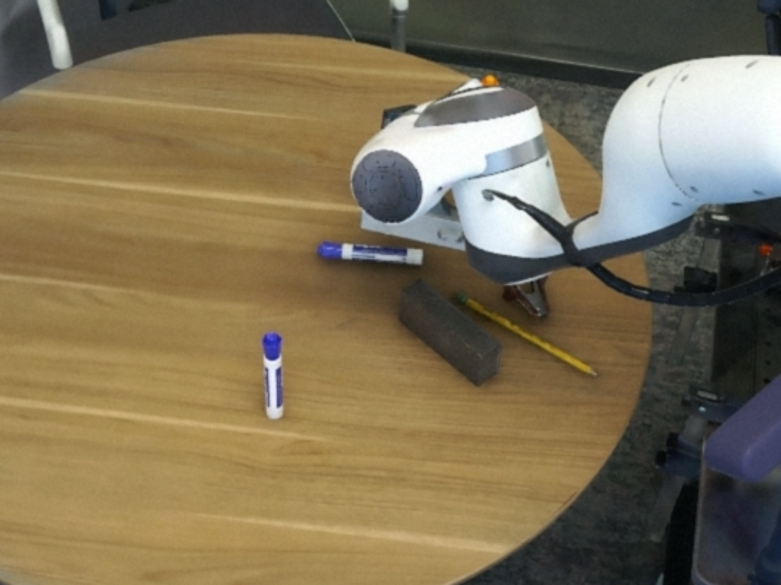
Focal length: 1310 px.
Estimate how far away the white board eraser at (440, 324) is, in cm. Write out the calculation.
Actual size ≈ 13.6 cm
Edge pixels: (400, 291), (498, 373)
Size in pixels = √((498 - 400)² + (373 - 291)²) = 128 px
Distance from the camera = focal length · actual size / size in pixels = 1310 · 13.6 / 128 = 139.2 cm
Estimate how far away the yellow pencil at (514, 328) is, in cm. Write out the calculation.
Actual size ≈ 18.7 cm
Edge pixels: (452, 292), (598, 376)
Size in pixels = √((598 - 452)² + (376 - 292)²) = 168 px
Distance from the camera = focal length · actual size / size in pixels = 1310 · 18.7 / 168 = 145.8 cm
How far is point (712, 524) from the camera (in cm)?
122.1
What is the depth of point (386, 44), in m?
2.952
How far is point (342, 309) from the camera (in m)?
1.458
